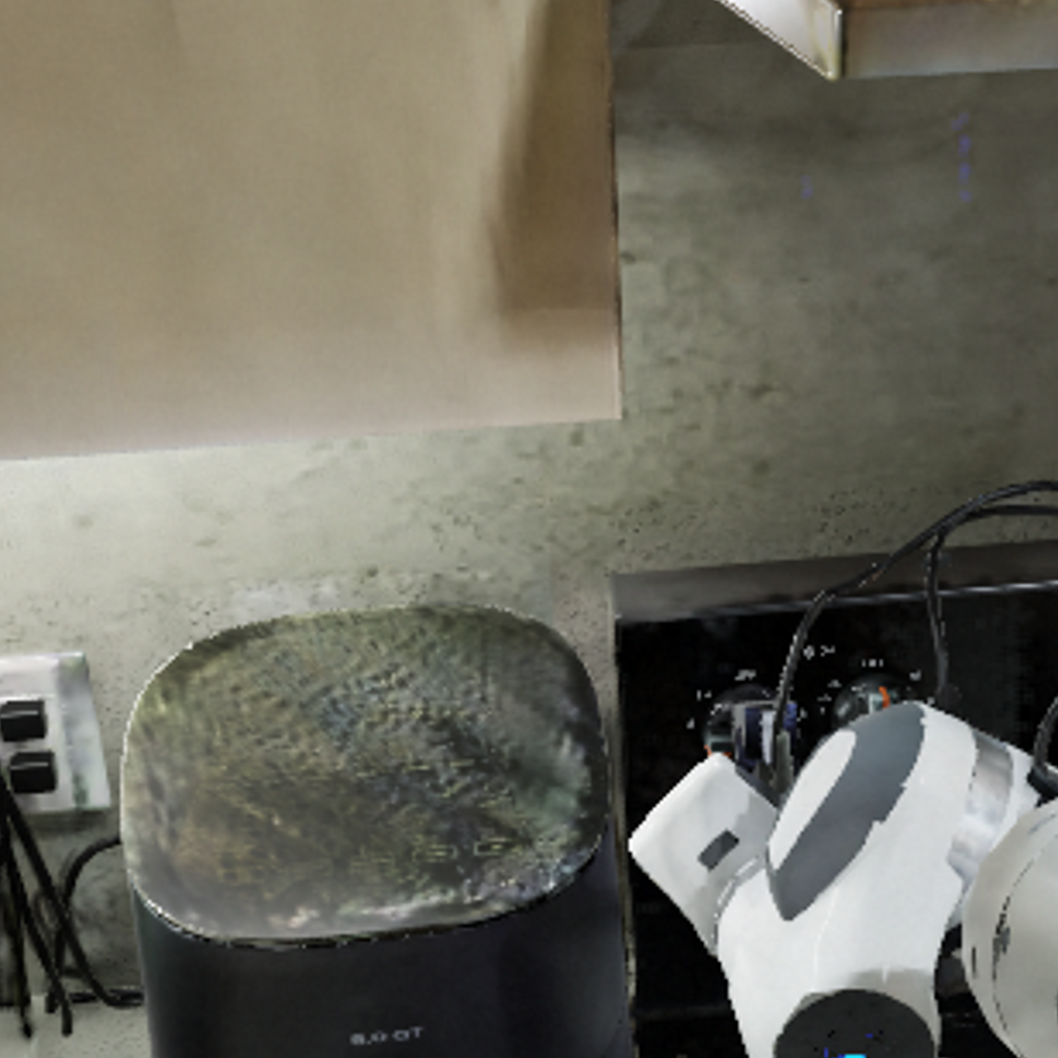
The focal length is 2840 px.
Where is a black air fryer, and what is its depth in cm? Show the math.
Location: (458, 1052)
Edge pixels: (147, 1020), (624, 980)
Span in the image = √((624 − 147)² + (1020 − 980)²) = 479 px
Physical span ≈ 24.8 cm
Distance = focal length × physical span ÷ span in the image = 2840 × 24.8 ÷ 479 = 147.0 cm
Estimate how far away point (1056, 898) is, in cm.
97.5
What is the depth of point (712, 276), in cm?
157.9
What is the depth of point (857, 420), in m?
1.649
